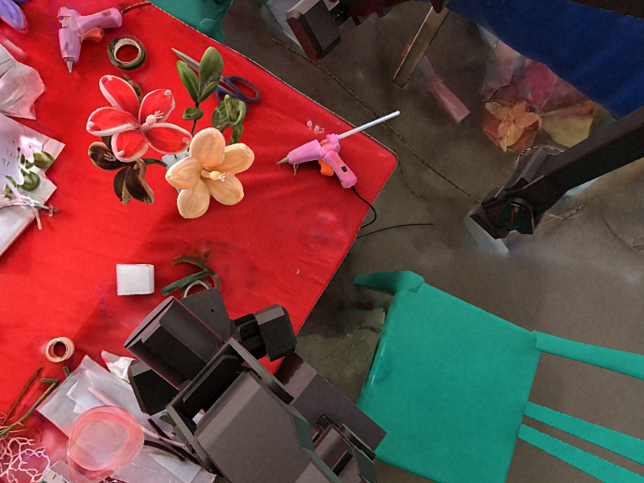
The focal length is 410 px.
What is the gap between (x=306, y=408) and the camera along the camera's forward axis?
0.596 metres

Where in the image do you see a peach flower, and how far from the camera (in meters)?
(213, 147), 0.502 meters

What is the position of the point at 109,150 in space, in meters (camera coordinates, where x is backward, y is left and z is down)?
(-0.579, 0.302, -0.129)

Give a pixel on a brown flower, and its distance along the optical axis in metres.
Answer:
(132,173), 0.584 metres

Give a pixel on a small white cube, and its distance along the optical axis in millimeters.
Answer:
(128,275), 654 millimeters

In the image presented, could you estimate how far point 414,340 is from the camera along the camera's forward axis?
86.0 centimetres

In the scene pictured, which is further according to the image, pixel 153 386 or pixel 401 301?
pixel 401 301

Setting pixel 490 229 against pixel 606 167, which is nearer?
pixel 606 167

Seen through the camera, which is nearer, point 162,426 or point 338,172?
point 162,426

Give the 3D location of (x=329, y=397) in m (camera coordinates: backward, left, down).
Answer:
(-0.605, -0.011, 0.231)

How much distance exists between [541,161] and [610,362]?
480 mm

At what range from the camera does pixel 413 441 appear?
82.7cm

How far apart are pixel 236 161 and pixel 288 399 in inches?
12.86

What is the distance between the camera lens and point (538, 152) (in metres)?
0.547

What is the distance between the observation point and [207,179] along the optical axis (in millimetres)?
541

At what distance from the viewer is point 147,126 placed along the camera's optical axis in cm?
53.3

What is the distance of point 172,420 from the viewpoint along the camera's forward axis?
65.2 centimetres

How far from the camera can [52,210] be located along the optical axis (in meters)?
0.678

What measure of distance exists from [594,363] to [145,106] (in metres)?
0.912

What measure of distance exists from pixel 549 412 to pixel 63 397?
0.906m
